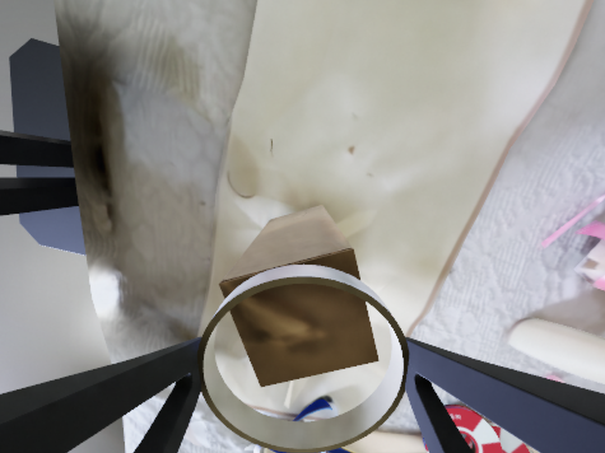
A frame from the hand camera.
What lateral offset do the fingertips have to make up to be aligned with the pink ribbon strand? Reply in plain English.
Answer:
About 30.5 centimetres right.
If the end effector travels 30 centimetres straight along where it's pointed, does it stop short of the pink ribbon strand?
Answer:
nope
